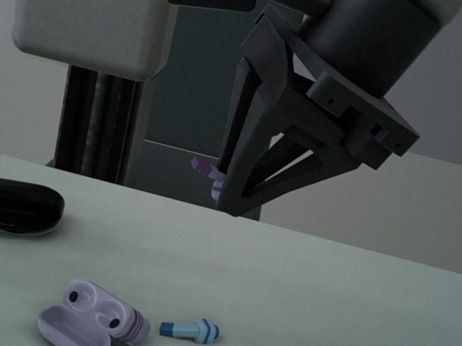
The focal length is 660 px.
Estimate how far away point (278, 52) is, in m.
0.34
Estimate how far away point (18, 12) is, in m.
0.71
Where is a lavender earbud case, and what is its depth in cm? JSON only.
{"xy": [100, 311], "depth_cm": 37.8}
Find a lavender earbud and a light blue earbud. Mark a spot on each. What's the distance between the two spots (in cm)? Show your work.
Lavender earbud: pixel (204, 165), depth: about 36.1 cm
Light blue earbud: pixel (204, 330), depth: about 40.6 cm
Gap across the image: about 10.3 cm
Depth gap = 40.6 - 36.1 = 4.5 cm
Distance = sqrt(gap across the image^2 + depth gap^2) = sqrt(10.3^2 + 4.5^2) = 11.2 cm
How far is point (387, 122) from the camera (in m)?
0.30
